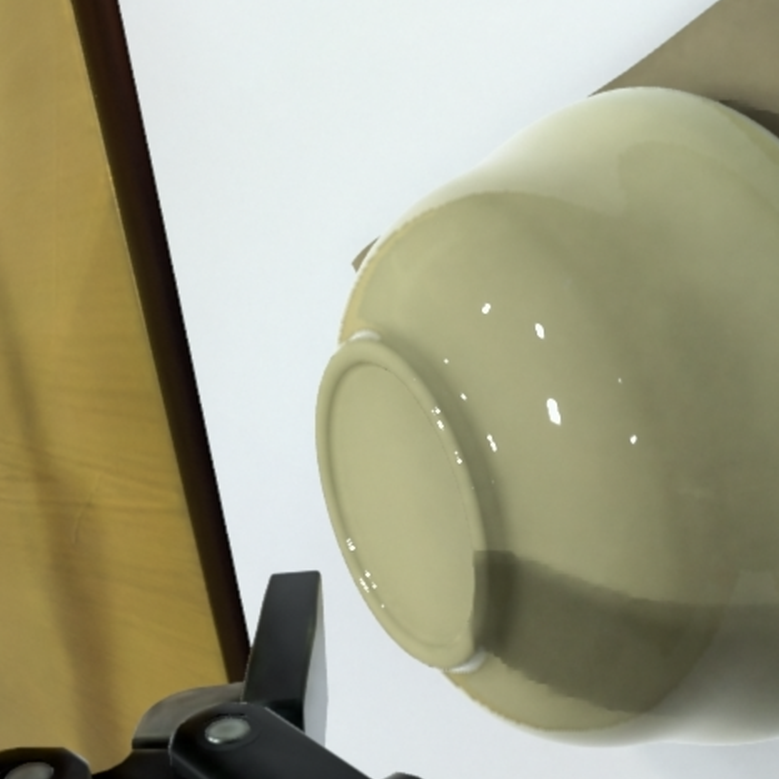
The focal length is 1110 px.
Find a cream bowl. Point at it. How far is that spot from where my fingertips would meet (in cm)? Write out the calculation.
Where the fingertips would meet: pixel (601, 583), depth ≈ 17.2 cm
Cream bowl: pixel (614, 476), depth ≈ 16.1 cm
Forward = object depth - fingertip depth = 16.1 - 17.2 = -1.1 cm
Right of the fingertips ≈ 0.0 cm
Down from the fingertips ≈ -1.7 cm
Straight-line distance = √(forward² + right² + down²) = √((-1.1)² + 0.0² + (-1.7)²) = 2.0 cm
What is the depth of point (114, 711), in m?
0.610
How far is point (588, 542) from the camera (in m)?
0.165
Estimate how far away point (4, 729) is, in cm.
84.1
